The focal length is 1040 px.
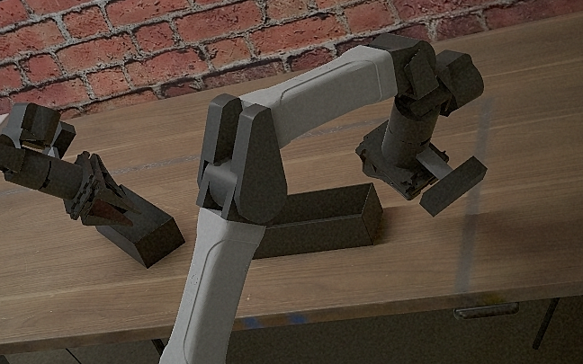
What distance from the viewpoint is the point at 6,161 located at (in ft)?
4.877

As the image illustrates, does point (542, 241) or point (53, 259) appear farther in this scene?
point (53, 259)

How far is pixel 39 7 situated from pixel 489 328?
131.1cm

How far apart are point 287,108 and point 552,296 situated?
0.443 m

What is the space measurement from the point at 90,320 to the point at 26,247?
0.330 metres

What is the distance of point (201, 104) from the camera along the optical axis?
2107 millimetres

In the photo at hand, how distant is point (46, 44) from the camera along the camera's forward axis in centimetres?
218.9

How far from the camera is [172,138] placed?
2.024 m

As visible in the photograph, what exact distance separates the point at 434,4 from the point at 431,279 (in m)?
0.719

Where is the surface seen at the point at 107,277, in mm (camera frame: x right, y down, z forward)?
(-299, 155, 1683)

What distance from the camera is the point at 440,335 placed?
2.603m

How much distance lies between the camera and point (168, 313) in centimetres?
153.9

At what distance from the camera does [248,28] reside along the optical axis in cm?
205.3

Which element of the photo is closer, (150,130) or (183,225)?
(183,225)

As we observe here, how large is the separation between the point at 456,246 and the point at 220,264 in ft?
1.398

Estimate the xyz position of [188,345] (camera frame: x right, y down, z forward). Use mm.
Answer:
(-113, 180, 1141)

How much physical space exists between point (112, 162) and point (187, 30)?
0.306 m

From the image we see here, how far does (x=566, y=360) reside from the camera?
7.830ft

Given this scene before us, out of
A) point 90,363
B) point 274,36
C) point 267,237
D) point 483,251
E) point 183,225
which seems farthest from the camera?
point 90,363

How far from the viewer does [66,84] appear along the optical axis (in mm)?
2242

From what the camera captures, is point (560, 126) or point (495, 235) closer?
point (495, 235)

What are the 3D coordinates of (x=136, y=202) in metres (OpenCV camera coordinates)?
(-0.270, 0.036, 1.801)

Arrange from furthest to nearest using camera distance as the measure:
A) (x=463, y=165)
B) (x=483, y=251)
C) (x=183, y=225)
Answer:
(x=183, y=225) → (x=483, y=251) → (x=463, y=165)
